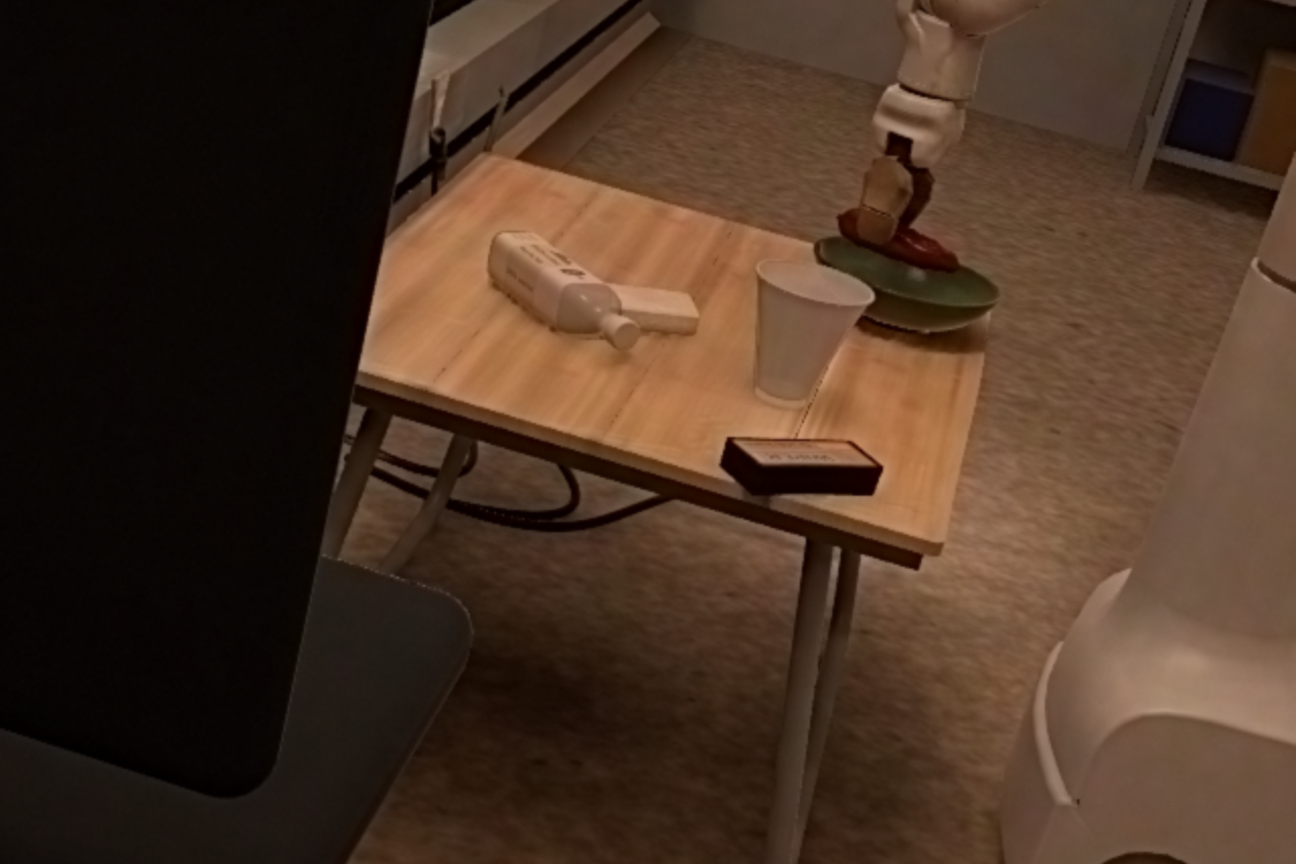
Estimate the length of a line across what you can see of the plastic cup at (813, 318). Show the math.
Real size ~ 12.5 cm
Edges: (812, 392), (815, 263)
Size in pixels = sqrt((815 - 812)**2 + (392 - 263)**2) = 129 px
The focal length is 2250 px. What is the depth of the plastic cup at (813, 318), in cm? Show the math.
Distance = focal length * real size / size in pixels = 2250 * 12.5 / 129 = 218.0 cm
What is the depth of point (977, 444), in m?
3.49
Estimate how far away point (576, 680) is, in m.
2.48
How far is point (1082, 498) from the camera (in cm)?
337.0
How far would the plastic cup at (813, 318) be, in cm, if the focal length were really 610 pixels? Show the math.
Distance = focal length * real size / size in pixels = 610 * 12.5 / 129 = 59.1 cm
